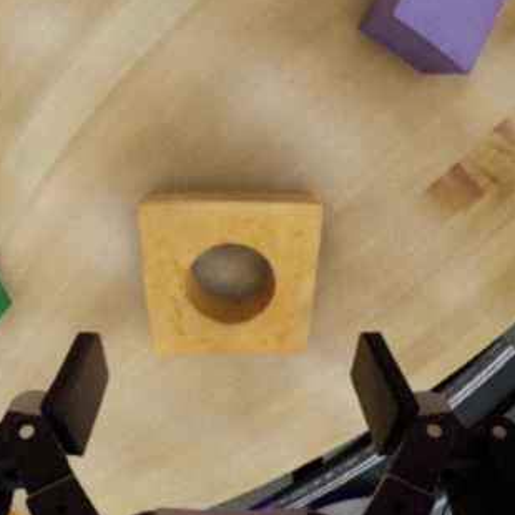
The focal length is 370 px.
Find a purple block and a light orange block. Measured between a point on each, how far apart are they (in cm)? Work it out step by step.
Purple block: at (429, 10), depth ≈ 8.6 cm
Light orange block: at (161, 243), depth ≈ 14.6 cm
Gap across the image ≈ 12.1 cm
Depth gap = 14.6 - 8.6 = 6.0 cm
Total distance = √(gap across the image² + depth gap²) = √(12.1² + 6.0²) = 13.5 cm
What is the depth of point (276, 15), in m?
0.120
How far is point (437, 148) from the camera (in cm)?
14.5
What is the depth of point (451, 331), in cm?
19.6
